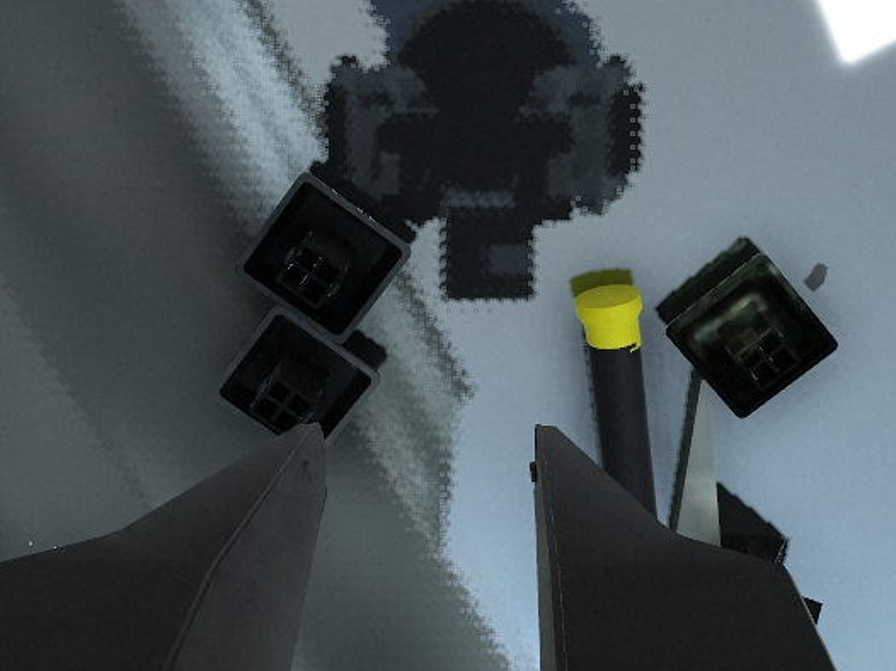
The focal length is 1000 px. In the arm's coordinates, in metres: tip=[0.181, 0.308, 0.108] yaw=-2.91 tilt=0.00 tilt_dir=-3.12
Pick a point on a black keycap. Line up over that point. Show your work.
Black keycap: at (283, 348)
Where the gripper would land: (458, 292)
Gap right in the image ≈ -0.023 m
Gap up in the image ≈ -0.008 m
Image right, in the arm's axes = (cos(yaw), sin(yaw)) = (cos(-2.91), sin(-2.91)) = (-0.973, -0.230)
Image up, in the arm's axes = (-sin(yaw), cos(yaw)) = (0.230, -0.973)
Move = gap right × image right + gap up × image up = -0.023 × (-0.973, -0.230) + (-0.008) × (0.230, -0.973) = (0.021, 0.013) m
New position = tip + move = (0.181, 0.308) + (0.021, 0.013) = (0.202, 0.321) m
Length of the move = √(0.021² + 0.013²) = 0.025 m
Lined up already (within 0.02 m)? 0.025 ≥ 0.02, so no
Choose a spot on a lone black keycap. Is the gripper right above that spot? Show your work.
Lone black keycap: at (765, 332)
Where the gripper would land: (458, 292)
Gap right in the image ≈ 0.039 m
Gap up in the image ≈ -0.002 m
Image right, in the arm's axes = (cos(yaw), sin(yaw)) = (cos(-2.91), sin(-2.91)) = (-0.973, -0.230)
Image up, in the arm's axes = (-sin(yaw), cos(yaw)) = (0.230, -0.973)
Move = gap right × image right + gap up × image up = 0.039 × (-0.973, -0.230) + (-0.002) × (0.230, -0.973) = (-0.038, -0.007) m
New position = tip + move = (0.181, 0.308) + (-0.038, -0.007) = (0.143, 0.301) m
Length of the move = √((-0.038)² + (-0.007)²) = 0.039 m
Lined up (within 0.02 m)? 0.039 ≥ 0.02, so no
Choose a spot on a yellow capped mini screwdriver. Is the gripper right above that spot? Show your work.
Yellow capped mini screwdriver: at (612, 310)
Where the gripper would land: (458, 292)
Gap right in the image ≈ 0.020 m
Gap up in the image ≈ -0.001 m
Image right, in the arm's axes = (cos(yaw), sin(yaw)) = (cos(-2.91), sin(-2.91)) = (-0.973, -0.230)
Image up, in the arm's axes = (-sin(yaw), cos(yaw)) = (0.230, -0.973)
Move = gap right × image right + gap up × image up = 0.020 × (-0.973, -0.230) + (-0.001) × (0.230, -0.973) = (-0.020, -0.004) m
New position = tip + move = (0.181, 0.308) + (-0.020, -0.004) = (0.161, 0.304) m
Length of the move = √((-0.020)² + (-0.004)²) = 0.02040 m
Lined up (within 0.02 m)? 0.02040 ≥ 0.02, so no
